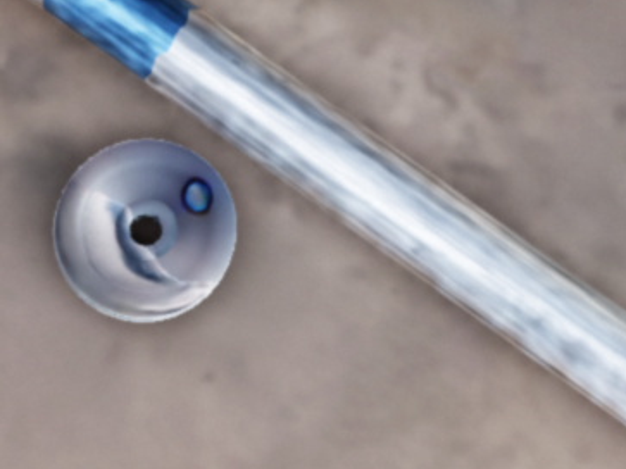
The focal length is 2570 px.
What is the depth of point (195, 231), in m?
1.239
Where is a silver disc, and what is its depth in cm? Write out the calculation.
Position in the image: (121, 273)
Opposite edges: (55, 229), (236, 229)
Span in the image = 236 − 55 = 181 px
Actual span ≈ 8.6 cm
Depth = focal length × actual span / span in the image = 2570 × 8.6 / 181 = 122.1 cm
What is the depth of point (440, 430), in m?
1.253
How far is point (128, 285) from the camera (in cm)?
122.9
